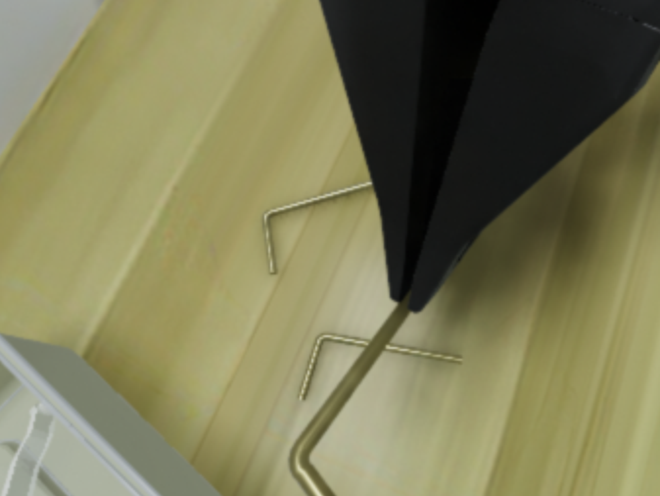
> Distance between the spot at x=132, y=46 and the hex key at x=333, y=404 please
304 millimeters.
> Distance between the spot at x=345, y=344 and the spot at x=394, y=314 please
110 millimeters.
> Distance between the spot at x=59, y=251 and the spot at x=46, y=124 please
89 millimeters.
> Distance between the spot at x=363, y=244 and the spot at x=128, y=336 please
140 millimeters.
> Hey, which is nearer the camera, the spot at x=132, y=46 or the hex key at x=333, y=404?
The hex key at x=333, y=404.
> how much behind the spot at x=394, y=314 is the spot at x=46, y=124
196 millimeters.
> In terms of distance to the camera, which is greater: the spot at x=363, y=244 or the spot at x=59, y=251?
The spot at x=59, y=251.
